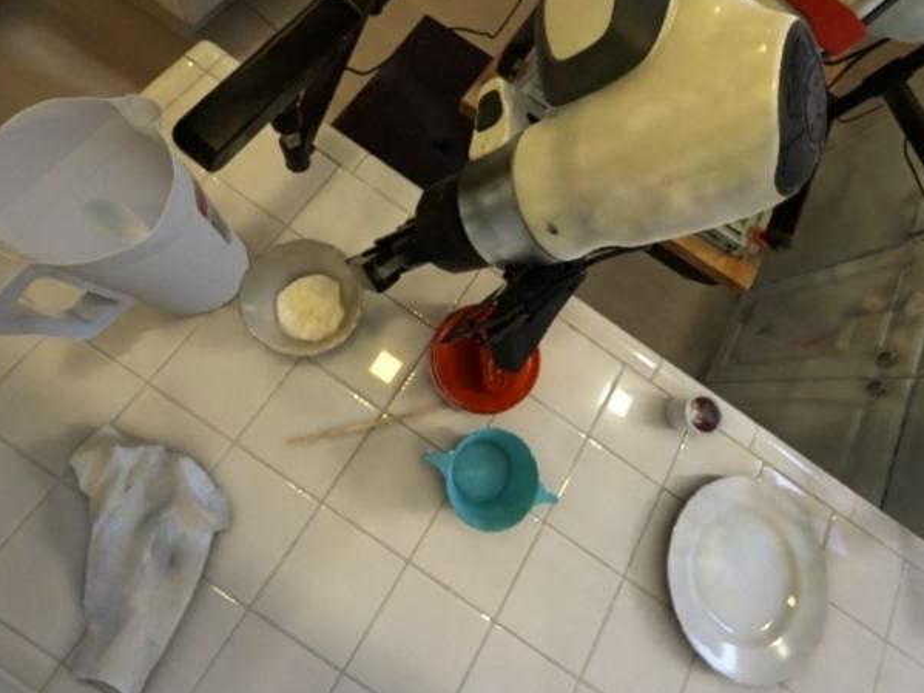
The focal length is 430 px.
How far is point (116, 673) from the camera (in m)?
0.376
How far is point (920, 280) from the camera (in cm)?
102.6
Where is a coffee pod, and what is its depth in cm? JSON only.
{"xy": [691, 411], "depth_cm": 51.1}
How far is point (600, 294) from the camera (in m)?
1.616
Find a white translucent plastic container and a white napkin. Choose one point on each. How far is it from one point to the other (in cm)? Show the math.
White translucent plastic container: at (139, 173), depth: about 40.5 cm
White napkin: at (158, 491), depth: about 41.3 cm
Offset in the image plane: about 30.2 cm
Depth offset = 41.3 - 40.5 = 0.8 cm
Straight-line distance = sqrt(offset in the image plane^2 + depth offset^2) = sqrt(30.2^2 + 0.8^2) = 30.2 cm
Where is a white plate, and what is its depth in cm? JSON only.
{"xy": [741, 533], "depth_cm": 52.4}
